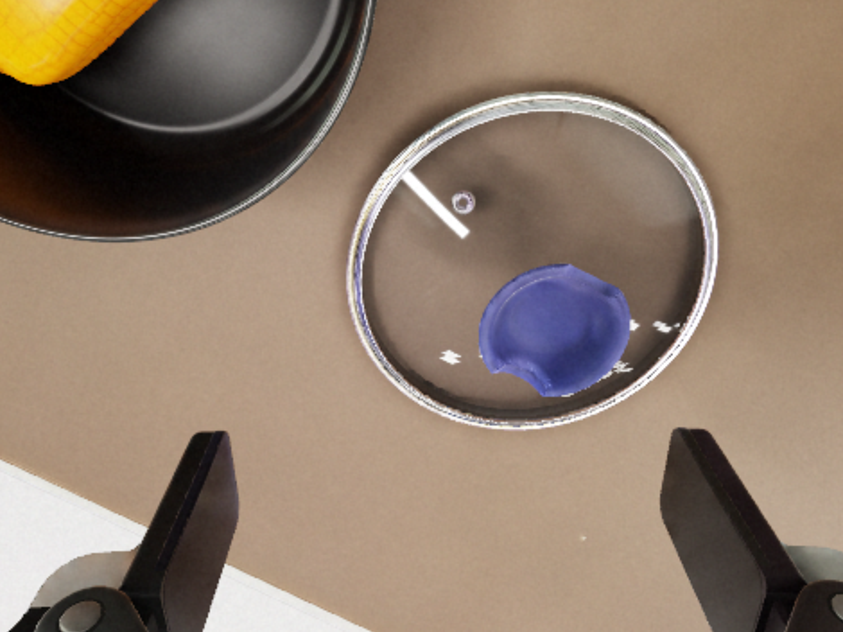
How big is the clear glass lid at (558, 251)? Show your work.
Physical span ~ 16.9 cm
Edges: (353, 320), (711, 200)
Span in the image = sqrt((711 - 353)**2 + (320 - 200)**2) = 378 px
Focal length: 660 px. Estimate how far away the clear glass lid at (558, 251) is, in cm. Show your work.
Distance from the camera = focal length * physical span / span in the image = 660 * 16.9 / 378 = 29.5 cm
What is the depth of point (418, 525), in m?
0.39
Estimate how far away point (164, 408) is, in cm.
34.1
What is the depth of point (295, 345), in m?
0.33
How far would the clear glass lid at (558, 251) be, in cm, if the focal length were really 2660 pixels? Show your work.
Distance from the camera = focal length * physical span / span in the image = 2660 * 16.9 / 378 = 118.9 cm
